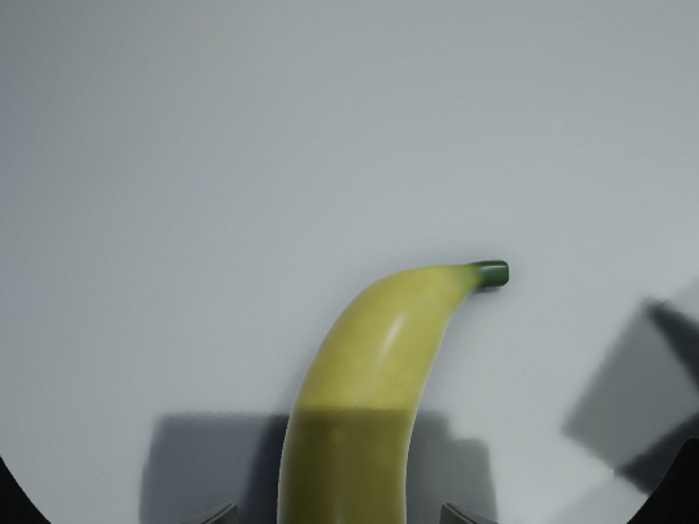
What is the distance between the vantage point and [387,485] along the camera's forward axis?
15.2cm

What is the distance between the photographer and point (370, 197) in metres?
0.227

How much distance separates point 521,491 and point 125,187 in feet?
0.650

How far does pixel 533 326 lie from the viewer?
196mm

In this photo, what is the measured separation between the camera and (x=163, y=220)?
0.771ft

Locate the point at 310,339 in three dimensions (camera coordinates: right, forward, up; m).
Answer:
(-0.015, 0.205, -0.029)

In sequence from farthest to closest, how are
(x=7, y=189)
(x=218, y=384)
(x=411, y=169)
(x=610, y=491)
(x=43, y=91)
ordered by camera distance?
(x=43, y=91)
(x=7, y=189)
(x=411, y=169)
(x=218, y=384)
(x=610, y=491)

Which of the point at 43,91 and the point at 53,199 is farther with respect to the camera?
the point at 43,91

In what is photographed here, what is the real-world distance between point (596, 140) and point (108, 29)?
0.245 m

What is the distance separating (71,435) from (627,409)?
19.3 centimetres

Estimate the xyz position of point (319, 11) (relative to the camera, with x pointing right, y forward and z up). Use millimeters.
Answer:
(-15, 274, 124)

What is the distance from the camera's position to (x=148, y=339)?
21.3 cm

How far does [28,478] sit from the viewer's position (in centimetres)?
19.7

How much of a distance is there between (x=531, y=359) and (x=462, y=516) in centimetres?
7.6

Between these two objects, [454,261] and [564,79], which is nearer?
[454,261]

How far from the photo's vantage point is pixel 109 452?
19.7 centimetres

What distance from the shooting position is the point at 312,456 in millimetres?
152

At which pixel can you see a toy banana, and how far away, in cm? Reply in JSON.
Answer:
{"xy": [369, 396], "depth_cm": 15.8}
